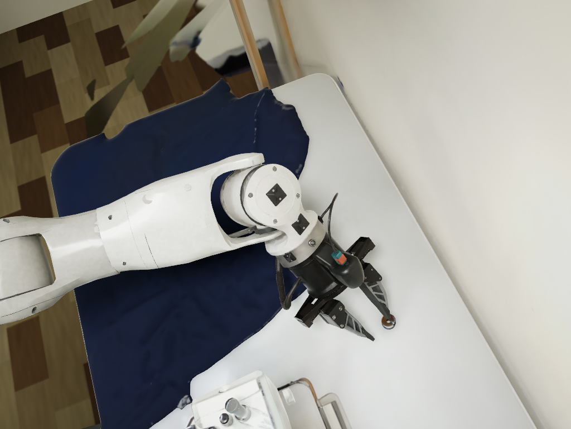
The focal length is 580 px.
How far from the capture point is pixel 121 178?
1.025 meters

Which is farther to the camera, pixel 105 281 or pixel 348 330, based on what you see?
pixel 105 281

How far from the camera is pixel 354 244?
32.22 inches

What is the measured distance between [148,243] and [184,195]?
68 mm

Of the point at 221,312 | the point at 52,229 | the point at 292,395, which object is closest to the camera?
the point at 292,395

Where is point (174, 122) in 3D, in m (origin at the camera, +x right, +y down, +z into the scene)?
(-0.204, -0.168, 1.073)

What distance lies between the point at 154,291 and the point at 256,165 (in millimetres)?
315

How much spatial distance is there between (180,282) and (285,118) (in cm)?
34.9

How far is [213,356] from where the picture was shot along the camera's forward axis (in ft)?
2.801

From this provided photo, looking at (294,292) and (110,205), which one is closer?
(110,205)

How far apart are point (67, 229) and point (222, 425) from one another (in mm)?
280

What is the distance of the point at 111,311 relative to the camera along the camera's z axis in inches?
35.50

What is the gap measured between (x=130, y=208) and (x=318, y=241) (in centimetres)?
23.3

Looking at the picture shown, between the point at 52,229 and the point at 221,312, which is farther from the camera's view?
the point at 221,312

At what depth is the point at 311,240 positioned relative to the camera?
727mm

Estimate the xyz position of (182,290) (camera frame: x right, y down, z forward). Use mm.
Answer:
(-160, 117, 903)

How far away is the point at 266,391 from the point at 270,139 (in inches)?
20.71

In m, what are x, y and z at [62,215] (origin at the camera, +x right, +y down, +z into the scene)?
(-0.385, 0.001, 1.010)

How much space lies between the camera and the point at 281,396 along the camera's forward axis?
821 mm

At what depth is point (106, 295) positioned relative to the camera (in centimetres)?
91.7

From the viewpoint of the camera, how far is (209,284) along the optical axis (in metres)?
0.903

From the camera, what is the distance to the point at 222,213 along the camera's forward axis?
37.94 inches

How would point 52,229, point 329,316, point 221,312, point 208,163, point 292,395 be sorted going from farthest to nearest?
point 208,163
point 221,312
point 329,316
point 52,229
point 292,395
